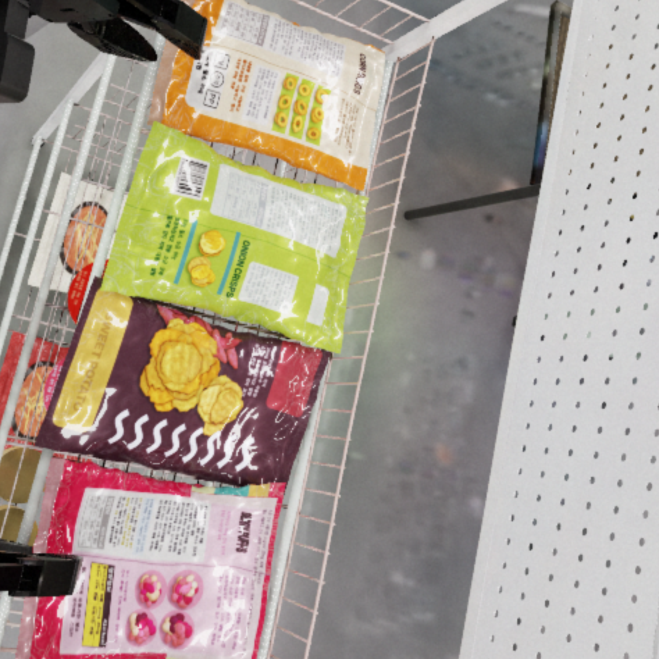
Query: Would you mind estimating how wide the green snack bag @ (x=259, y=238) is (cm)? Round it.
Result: 15 cm
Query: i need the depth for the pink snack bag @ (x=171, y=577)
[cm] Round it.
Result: 86 cm
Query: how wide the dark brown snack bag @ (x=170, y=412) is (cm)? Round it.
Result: 14 cm
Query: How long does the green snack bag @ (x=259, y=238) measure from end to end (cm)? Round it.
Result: 24 cm
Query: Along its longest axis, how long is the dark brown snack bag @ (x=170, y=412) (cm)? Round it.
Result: 24 cm
